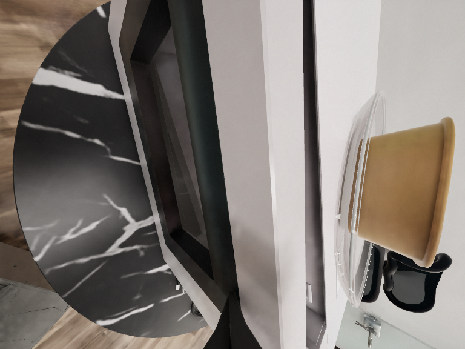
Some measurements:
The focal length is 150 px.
[request] What lateral correction lines the TCP up with the glass turntable plate at [353, 284]?
(A) right by 3.7 inches (B) left by 3.7 inches
[reply] (A)
[request] Along the hand's up/down axis, how far is the spot at [332, 193] from the gripper's pointing line?
(A) down by 2.9 inches (B) up by 2.9 inches
[reply] (B)
[request] how far from the spot at [155, 110] are the gripper tips right now
(A) 5.1 inches (B) 8.0 inches (C) 2.1 inches (D) 3.3 inches
[reply] (B)
[request] Tell me the distance from the camera to the glass turntable plate at [353, 284].
(A) 7.5 inches (B) 4.5 inches (C) 1.7 inches (D) 2.7 inches
[reply] (B)
[request] Fingertips to the spot at [56, 53]: how far?
(A) 24.2 inches (B) 12.8 inches (C) 45.9 inches (D) 6.7 inches
[reply] (B)
[request] The spot at [332, 193] sideways from the fingers: how far?
(A) right by 3.2 inches (B) left by 3.2 inches
[reply] (A)
